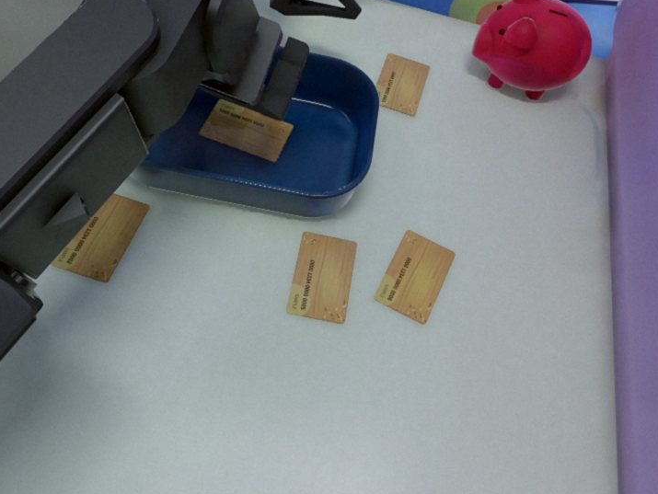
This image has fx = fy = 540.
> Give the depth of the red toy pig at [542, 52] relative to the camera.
578 mm
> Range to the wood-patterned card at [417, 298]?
508 mm
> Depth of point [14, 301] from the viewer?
239 mm
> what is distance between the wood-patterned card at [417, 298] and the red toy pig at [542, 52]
307 mm
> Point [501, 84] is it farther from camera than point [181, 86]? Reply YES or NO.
YES
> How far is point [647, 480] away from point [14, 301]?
431 mm
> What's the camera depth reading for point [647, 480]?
393 mm
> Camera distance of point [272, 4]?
539 mm
